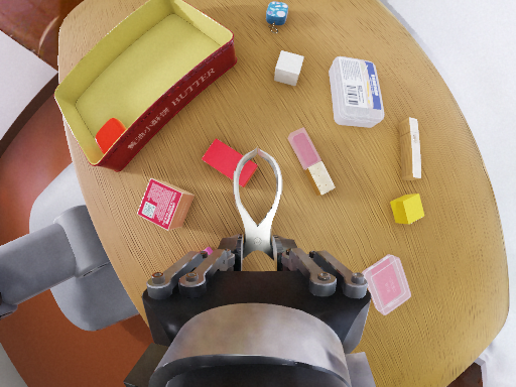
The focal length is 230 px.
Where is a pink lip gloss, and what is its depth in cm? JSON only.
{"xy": [315, 177], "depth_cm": 25.9}
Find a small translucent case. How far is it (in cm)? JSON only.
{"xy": [389, 268], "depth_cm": 24.8}
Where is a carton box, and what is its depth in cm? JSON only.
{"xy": [169, 216], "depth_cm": 23.1}
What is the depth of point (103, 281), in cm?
57.5
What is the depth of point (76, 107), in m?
0.285
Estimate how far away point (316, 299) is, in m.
0.079
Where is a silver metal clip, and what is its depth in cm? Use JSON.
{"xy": [253, 233], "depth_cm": 18.3}
